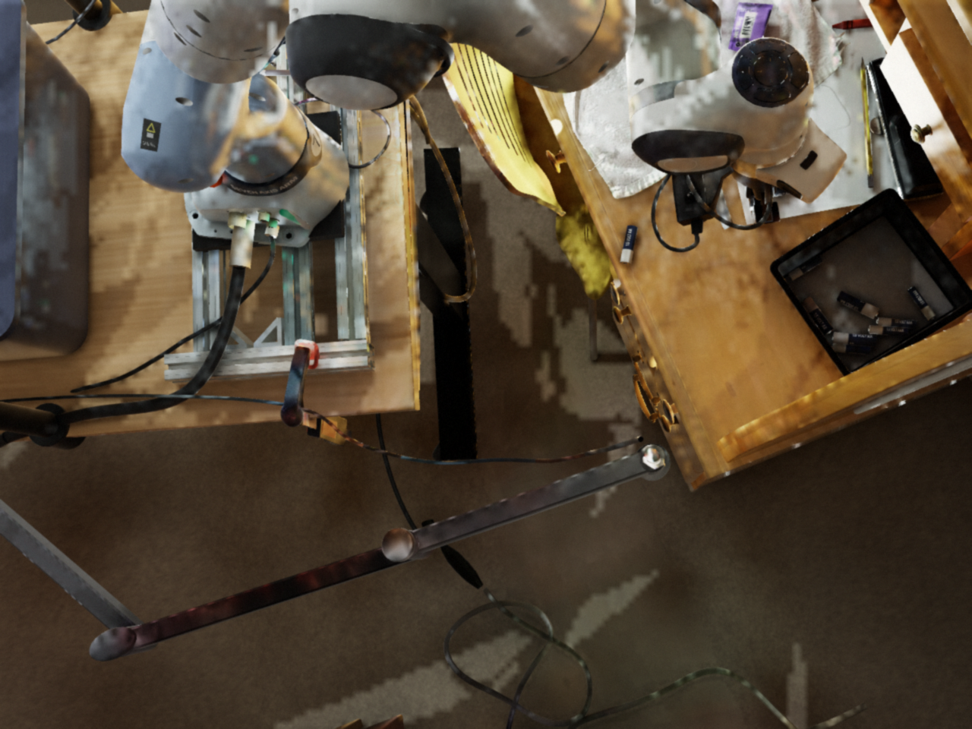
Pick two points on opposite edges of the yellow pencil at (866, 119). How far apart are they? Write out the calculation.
Physical span: about 17.5 cm
Opposite edges: (862, 57), (871, 188)
Span in pixels = sqrt((871 - 862)^2 + (188 - 57)^2) = 131 px
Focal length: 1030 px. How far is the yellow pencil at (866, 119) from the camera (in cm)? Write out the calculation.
Distance = focal length * physical span / span in pixels = 1030 * 17.5 / 131 = 137.6 cm
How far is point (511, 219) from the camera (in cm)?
216.1
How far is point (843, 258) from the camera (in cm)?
126.8
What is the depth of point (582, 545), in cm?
202.8
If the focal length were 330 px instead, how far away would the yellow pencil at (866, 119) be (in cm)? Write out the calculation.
Distance = focal length * physical span / span in pixels = 330 * 17.5 / 131 = 44.1 cm
